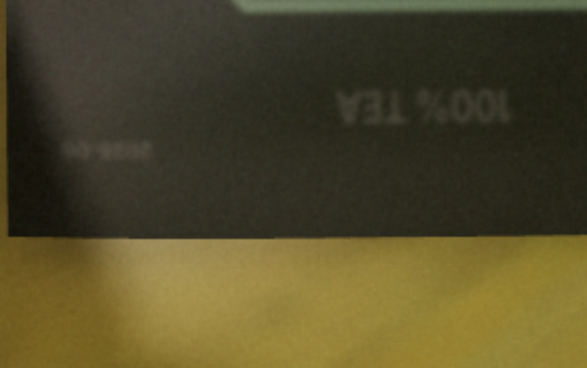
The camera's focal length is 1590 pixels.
Input: From this vantage point, how far off is the spot at <423, 130> (millimetres)?
Output: 150 millimetres
Input: Checking: how far is the spot at <573, 178> from my camera right now (millimetres)?
Output: 150 millimetres
Input: Work out how far the spot at <119, 11> is from the spot at <172, 96>. Measure in millimetres.
Output: 9 millimetres
